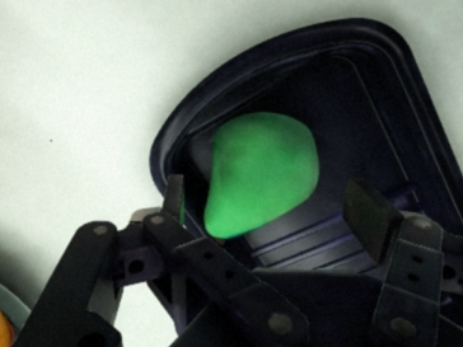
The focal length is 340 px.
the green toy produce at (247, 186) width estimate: 5.6 centimeters
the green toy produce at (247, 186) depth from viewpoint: 16.8 centimeters
